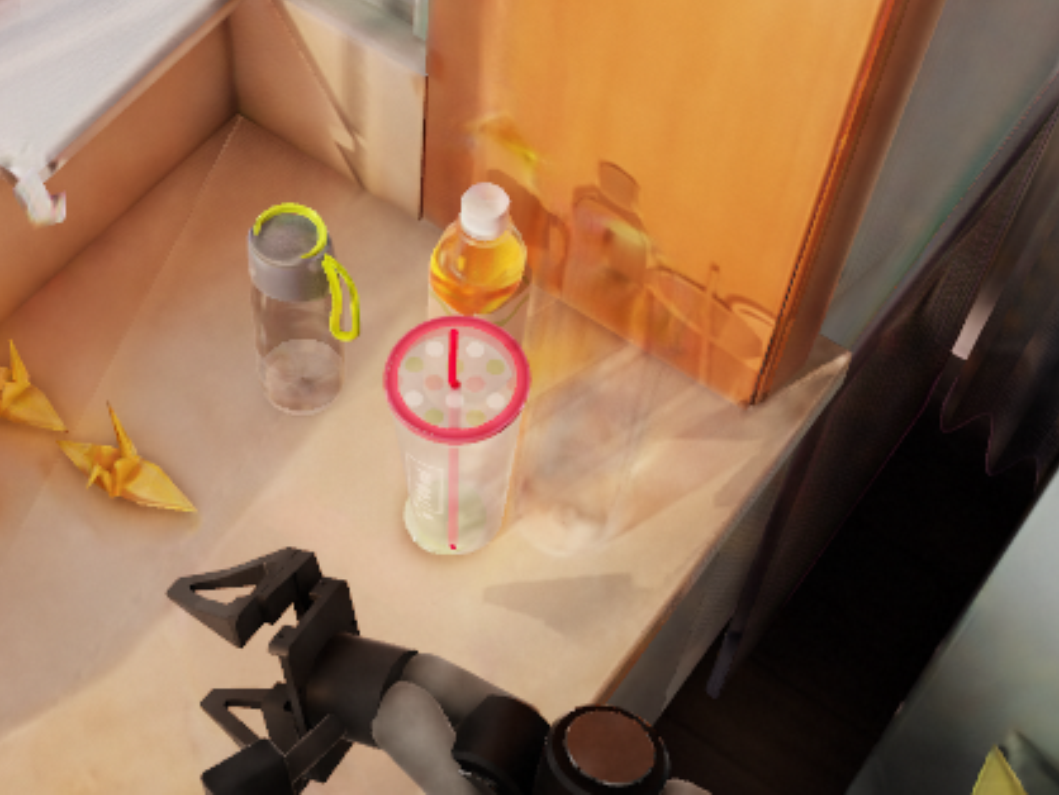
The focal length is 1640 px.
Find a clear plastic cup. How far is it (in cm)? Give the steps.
Pixel: (467, 406)
Edges: (398, 444), (518, 424)
Size in pixels = √((518 - 398)² + (444 - 424)²) = 122 px
Real size ≈ 7.7 cm
Distance = focal length · real size / size in pixels = 1640 · 7.7 / 122 = 103.5 cm
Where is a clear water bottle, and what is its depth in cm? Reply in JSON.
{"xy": [279, 335], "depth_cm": 113.4}
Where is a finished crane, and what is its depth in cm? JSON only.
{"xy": [110, 472], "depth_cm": 117.9}
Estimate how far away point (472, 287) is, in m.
1.08
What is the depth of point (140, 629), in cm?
112.4
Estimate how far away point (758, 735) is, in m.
1.87
